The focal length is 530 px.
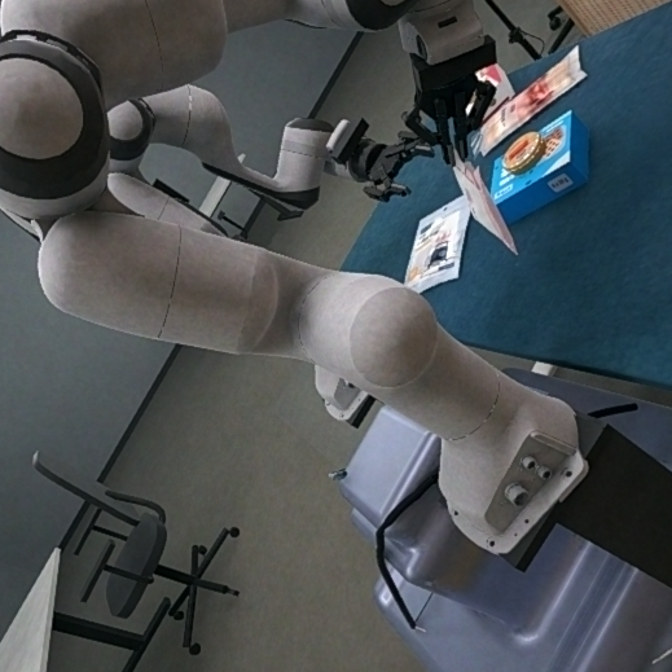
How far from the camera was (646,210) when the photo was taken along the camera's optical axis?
79.7cm

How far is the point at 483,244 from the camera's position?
1.081 metres

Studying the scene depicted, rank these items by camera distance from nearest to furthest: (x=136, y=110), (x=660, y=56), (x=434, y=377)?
(x=434, y=377)
(x=136, y=110)
(x=660, y=56)

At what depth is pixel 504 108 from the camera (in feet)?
4.138

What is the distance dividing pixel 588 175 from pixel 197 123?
27.14 inches

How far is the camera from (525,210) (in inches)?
39.77

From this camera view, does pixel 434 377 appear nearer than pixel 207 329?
No

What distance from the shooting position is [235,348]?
50.9 cm

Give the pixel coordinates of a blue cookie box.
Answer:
[510,200]

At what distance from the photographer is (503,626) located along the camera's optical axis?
0.995m

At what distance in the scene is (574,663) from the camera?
861 mm

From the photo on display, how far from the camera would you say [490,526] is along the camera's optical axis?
0.662 metres

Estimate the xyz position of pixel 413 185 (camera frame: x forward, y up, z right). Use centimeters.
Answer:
(149.1, 41.0, 21.2)

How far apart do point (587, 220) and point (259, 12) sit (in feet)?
1.925

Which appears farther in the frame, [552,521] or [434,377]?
[552,521]

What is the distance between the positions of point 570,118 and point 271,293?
74.2cm

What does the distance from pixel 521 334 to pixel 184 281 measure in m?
0.595

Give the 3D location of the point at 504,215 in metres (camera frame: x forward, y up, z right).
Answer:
(1.031, 0.226, 0.318)
